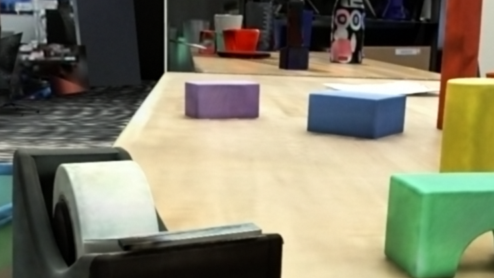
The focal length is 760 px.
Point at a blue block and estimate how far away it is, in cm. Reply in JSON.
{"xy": [325, 105], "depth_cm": 74.4}
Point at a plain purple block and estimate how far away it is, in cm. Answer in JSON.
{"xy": [228, 93], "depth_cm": 83.0}
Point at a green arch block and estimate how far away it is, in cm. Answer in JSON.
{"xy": [422, 231], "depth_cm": 31.5}
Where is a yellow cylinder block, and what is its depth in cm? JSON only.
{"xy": [479, 152], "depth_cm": 43.4}
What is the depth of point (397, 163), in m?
0.60
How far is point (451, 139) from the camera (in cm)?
44.1
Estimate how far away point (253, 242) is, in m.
0.13
